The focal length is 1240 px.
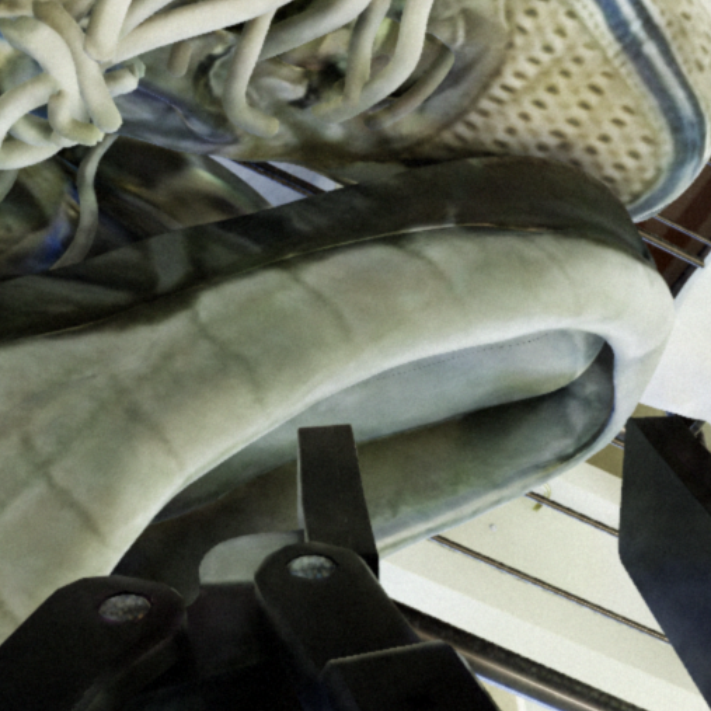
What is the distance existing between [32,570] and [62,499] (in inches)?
0.51

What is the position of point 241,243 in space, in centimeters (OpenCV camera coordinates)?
(-2.2, -2.2, 23.8)

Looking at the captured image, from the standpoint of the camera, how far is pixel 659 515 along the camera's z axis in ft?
0.512

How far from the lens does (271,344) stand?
8.74 inches

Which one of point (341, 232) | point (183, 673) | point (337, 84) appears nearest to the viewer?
point (183, 673)

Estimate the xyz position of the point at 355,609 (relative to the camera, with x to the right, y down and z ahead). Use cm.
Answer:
(0.0, 2.3, 11.4)

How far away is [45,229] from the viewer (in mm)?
278

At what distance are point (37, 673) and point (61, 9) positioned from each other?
0.426ft

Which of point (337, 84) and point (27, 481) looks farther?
point (337, 84)

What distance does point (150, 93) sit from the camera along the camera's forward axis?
24.9 cm

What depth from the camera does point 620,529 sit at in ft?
0.568

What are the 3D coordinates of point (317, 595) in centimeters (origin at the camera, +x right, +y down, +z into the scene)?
(-0.4, 2.2, 11.6)

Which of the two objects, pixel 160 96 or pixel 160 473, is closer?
pixel 160 473

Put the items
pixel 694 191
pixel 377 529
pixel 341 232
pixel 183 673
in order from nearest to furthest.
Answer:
pixel 183 673 → pixel 341 232 → pixel 377 529 → pixel 694 191

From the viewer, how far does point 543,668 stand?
1.381 feet

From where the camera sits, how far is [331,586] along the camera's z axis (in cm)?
11.8

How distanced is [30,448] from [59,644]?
117mm

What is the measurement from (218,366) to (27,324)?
4.7 centimetres

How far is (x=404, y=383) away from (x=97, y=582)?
0.158 m

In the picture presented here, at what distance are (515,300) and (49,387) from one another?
0.087 meters

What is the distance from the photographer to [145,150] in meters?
0.302

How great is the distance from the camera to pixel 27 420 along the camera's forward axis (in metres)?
0.225

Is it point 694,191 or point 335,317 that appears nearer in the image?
point 335,317
